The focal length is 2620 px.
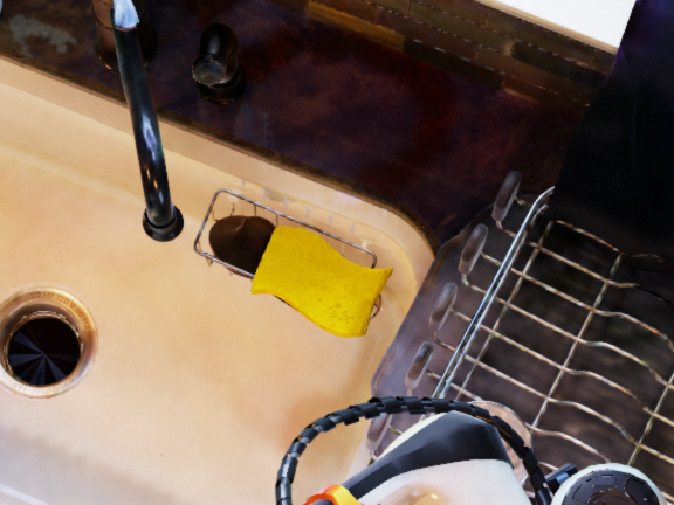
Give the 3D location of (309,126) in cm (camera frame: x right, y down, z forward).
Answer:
(-2.6, -11.8, 246.4)

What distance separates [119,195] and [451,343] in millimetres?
445

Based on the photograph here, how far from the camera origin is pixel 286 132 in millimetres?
2462

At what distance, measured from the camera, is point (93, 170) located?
2.647m

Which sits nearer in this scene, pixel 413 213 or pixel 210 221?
pixel 413 213

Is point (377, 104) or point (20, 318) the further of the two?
point (20, 318)

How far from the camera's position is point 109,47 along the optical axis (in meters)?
2.428

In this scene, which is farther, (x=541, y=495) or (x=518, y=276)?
(x=518, y=276)

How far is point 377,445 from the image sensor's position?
7.499 feet

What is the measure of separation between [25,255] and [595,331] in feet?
2.023

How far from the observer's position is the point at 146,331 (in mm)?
2639

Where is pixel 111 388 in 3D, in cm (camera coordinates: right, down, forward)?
(-22.6, 13.7, 262.5)

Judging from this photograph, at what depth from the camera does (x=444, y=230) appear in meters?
2.441

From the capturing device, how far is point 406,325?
2.397 meters

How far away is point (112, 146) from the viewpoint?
8.450ft

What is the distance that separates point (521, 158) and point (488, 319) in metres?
0.167

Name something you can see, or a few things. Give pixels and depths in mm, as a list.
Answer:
- faucet spout (150,159): 2175 mm
- yellow sponge (304,255): 2489 mm
- sink drain (55,360): 2685 mm
- sink side sprayer (220,83): 2438 mm
- wire sink caddy (236,269): 2504 mm

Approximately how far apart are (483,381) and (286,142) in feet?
0.975
